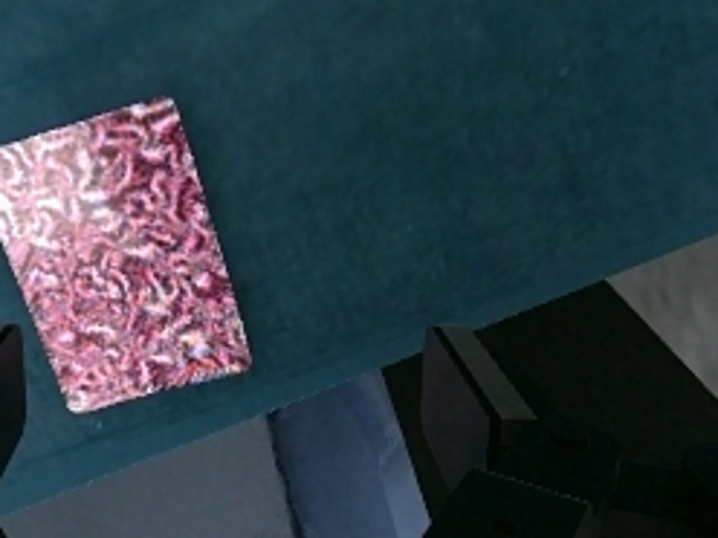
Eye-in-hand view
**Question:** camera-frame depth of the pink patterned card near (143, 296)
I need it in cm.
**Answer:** 23.0 cm

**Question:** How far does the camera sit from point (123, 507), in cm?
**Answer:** 43.1 cm

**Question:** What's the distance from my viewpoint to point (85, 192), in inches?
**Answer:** 8.4 in

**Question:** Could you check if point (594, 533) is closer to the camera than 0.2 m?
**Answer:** yes

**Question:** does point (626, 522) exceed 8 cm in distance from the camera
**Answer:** yes

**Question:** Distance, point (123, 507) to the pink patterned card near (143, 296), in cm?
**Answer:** 24.3 cm

